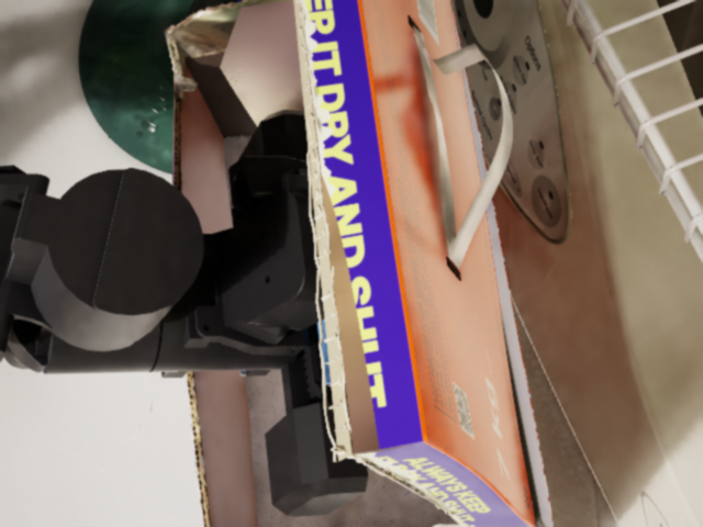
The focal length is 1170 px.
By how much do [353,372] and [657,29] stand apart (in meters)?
0.45

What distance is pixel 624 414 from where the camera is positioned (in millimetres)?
736

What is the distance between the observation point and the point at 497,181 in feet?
1.56

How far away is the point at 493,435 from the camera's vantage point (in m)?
0.46

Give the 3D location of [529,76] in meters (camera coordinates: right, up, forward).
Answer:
(0.116, 0.122, 0.765)

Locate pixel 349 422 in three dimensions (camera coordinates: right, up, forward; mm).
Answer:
(-1, -50, 371)

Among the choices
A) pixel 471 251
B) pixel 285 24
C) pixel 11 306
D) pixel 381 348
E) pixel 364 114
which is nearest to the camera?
pixel 381 348

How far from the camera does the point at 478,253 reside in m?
0.52

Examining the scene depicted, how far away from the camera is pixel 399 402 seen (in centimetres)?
37.1

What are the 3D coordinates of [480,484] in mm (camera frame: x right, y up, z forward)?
(47, -81, 427)

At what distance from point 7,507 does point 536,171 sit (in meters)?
0.43

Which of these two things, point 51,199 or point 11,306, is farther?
point 11,306

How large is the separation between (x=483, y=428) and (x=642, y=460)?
1.061 feet

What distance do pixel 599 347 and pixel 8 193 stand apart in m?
0.40

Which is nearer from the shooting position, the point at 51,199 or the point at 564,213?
the point at 51,199

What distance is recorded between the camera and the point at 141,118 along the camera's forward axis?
2.987ft

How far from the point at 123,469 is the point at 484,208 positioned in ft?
1.43

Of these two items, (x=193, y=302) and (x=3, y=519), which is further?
(x=3, y=519)

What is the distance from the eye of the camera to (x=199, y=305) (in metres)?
0.51

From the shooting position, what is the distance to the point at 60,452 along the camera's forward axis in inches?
32.59

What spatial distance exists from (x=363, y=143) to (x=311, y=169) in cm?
2.0

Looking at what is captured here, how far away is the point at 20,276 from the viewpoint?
45.7cm

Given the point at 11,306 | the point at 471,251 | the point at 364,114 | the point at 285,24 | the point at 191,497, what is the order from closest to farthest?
the point at 364,114 → the point at 11,306 → the point at 471,251 → the point at 285,24 → the point at 191,497
